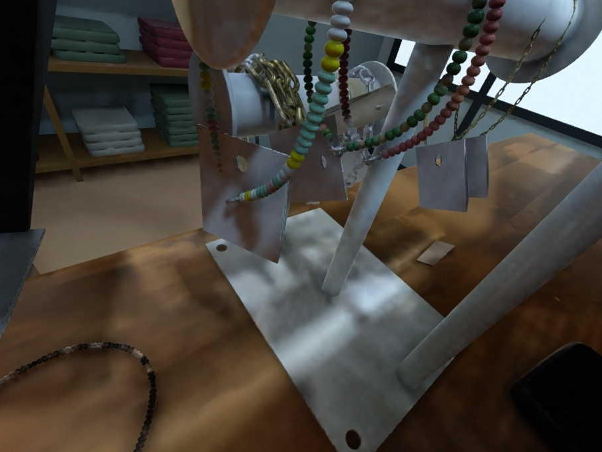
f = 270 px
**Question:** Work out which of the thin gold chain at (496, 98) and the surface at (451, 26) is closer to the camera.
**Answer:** the surface at (451, 26)

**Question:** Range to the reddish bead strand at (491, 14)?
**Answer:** about 2.4 in

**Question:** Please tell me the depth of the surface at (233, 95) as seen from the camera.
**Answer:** about 3.8 in

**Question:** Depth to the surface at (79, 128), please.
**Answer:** about 55.1 in

